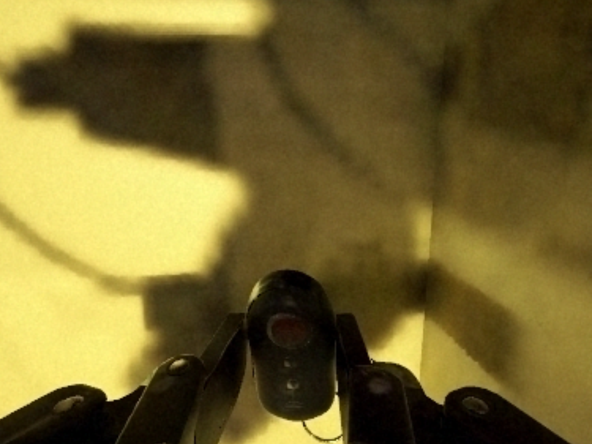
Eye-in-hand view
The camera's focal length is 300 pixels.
Looking through the camera, the car key fob at (297,312) is about 10.0 cm away.
Along the camera's viewing axis, the spot at pixel (404,84) is 12.2 cm out.
The camera sees the spot at pixel (218,400) at a depth of 8.6 cm.
How much farther the spot at pixel (123,372) is than the spot at pixel (523,277) from the camera: 6.6 cm.
